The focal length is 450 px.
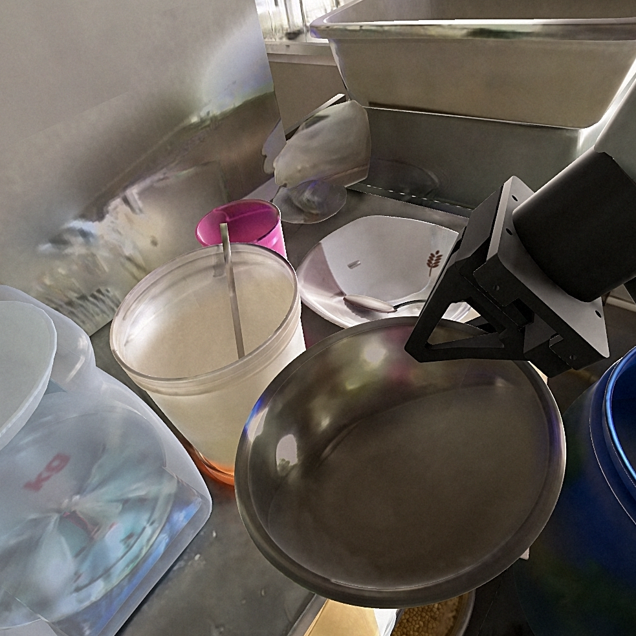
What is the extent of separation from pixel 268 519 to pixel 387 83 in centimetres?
56.4

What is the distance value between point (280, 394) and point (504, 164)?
469 mm

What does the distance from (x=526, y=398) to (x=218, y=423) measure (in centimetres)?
20.2

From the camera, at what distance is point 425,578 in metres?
0.219

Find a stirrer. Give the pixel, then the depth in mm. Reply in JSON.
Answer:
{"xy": [240, 339], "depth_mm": 379}

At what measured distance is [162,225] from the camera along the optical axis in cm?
59.2

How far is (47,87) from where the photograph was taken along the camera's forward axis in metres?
0.440

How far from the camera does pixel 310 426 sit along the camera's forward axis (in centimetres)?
28.9

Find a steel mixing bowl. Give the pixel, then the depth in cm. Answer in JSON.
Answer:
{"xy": [454, 497], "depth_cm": 27.8}

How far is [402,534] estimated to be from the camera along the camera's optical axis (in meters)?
0.270

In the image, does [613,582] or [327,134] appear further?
[613,582]

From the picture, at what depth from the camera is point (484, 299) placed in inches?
8.53

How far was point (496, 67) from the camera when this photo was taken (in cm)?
50.0

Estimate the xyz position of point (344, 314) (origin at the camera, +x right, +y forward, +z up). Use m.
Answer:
(0.028, 0.481, 0.003)

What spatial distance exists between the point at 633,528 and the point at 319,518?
0.650 m

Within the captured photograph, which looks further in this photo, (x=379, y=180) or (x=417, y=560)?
(x=379, y=180)

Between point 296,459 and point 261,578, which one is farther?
point 261,578

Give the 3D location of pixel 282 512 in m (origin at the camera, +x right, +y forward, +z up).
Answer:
(-0.020, 0.253, -0.110)

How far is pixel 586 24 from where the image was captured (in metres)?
0.412
